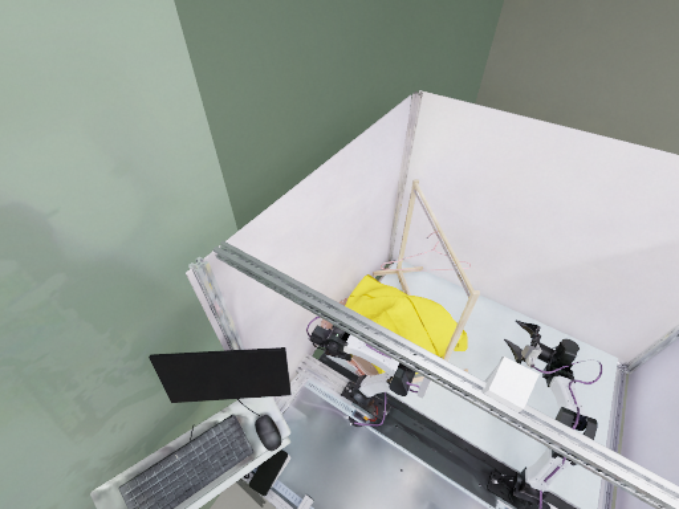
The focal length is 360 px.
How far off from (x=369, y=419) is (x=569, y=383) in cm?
72.0

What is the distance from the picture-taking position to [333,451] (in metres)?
1.364

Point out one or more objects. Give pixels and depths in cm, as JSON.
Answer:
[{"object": "wooden clothes rack", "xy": [455, 336], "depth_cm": 129.0}, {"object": "computer mouse", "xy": [267, 432], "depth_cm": 105.4}, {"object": "computer keyboard", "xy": [220, 455], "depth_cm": 101.9}]

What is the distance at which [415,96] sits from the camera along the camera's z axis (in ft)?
4.377

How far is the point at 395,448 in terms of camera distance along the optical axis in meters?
1.370

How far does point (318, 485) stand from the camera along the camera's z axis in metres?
1.289

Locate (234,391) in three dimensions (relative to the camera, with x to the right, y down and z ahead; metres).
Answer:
(-0.289, 0.376, 0.989)

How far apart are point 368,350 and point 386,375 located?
157 mm

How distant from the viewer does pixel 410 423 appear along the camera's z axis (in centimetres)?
142.9

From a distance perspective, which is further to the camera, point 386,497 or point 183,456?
point 386,497

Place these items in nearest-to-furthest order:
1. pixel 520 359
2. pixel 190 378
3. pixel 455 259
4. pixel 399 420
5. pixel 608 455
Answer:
pixel 608 455 < pixel 190 378 < pixel 455 259 < pixel 520 359 < pixel 399 420

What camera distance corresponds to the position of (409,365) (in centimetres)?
58.9

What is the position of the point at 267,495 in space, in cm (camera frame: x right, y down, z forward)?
(-24.8, 82.6, 124.0)

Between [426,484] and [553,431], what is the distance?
0.968 m

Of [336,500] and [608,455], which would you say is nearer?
[608,455]

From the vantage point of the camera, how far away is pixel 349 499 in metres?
1.262

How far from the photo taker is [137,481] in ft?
3.144

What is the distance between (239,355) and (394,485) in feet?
2.704
